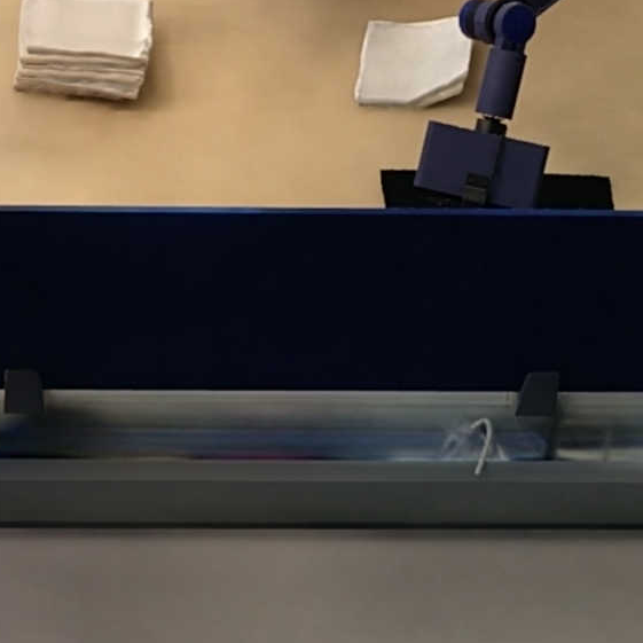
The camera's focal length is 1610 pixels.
(1) From this vantage point, how far off is point column 557, row 470? Answer in a sentence.
Solution: By my estimate, point column 557, row 470 is 6.0 feet from the camera.
(2) What's the camera depth reading for the folded white towel at column 437, row 69? Answer in a sentence.
Solution: The camera is separated from the folded white towel at column 437, row 69 by 7.3 feet.
(3) Please tell me the depth of point column 81, row 21 as seen from the camera. Answer in a sentence.
Solution: The camera sees point column 81, row 21 at a depth of 7.1 feet.
(4) Range to point column 44, row 525? Answer in a sentence.
Solution: The depth of point column 44, row 525 is 6.2 feet.
